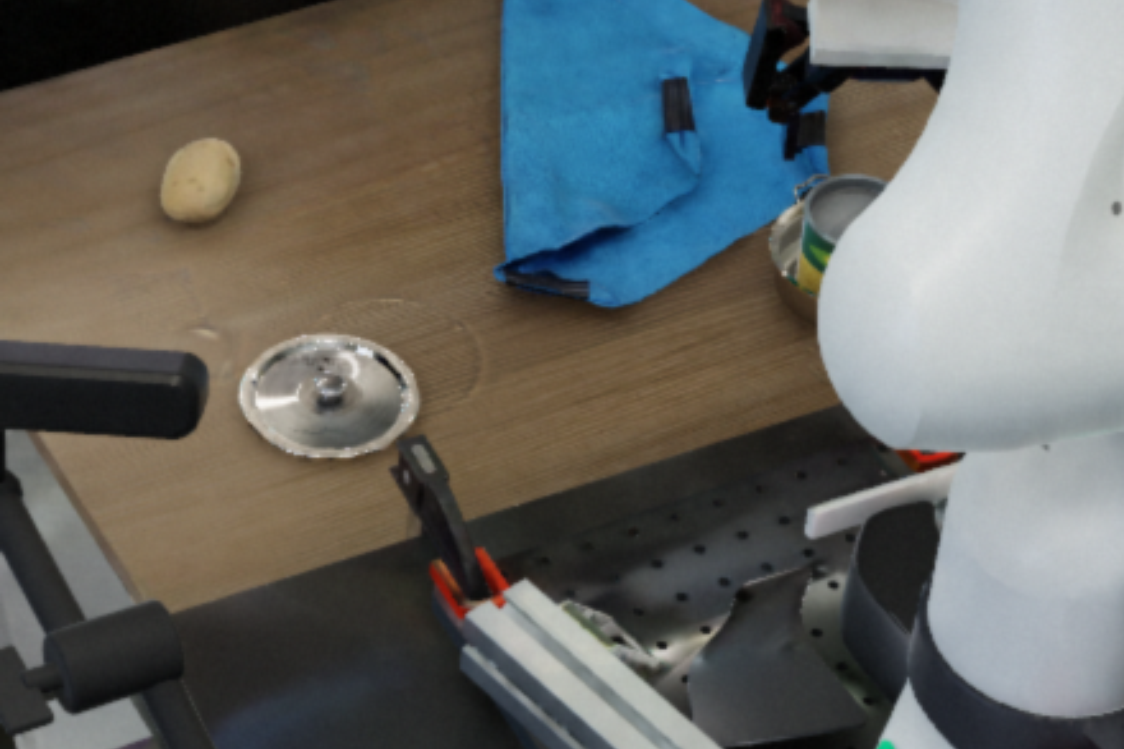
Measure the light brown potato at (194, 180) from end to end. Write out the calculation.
True size ≈ 4.3 cm
Edge pixels: (163, 180), (239, 180)
Size in pixels = 239 - 163 = 76 px
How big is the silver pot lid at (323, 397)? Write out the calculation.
True size ≈ 9.7 cm
Edge pixels: (240, 397), (418, 397)
Size in pixels = 418 - 240 = 178 px
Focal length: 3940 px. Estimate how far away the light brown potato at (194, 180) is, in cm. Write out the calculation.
Depth = focal length * true size / size in pixels = 3940 * 4.3 / 76 = 222.9 cm
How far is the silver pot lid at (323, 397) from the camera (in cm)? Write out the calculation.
Depth = focal length * true size / size in pixels = 3940 * 9.7 / 178 = 214.7 cm
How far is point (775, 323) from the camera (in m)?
2.256
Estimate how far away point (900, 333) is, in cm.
151.9
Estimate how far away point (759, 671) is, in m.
1.911
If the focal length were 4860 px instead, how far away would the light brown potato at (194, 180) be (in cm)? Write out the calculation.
Depth = focal length * true size / size in pixels = 4860 * 4.3 / 76 = 275.0 cm
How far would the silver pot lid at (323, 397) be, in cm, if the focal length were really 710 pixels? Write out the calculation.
Depth = focal length * true size / size in pixels = 710 * 9.7 / 178 = 38.7 cm
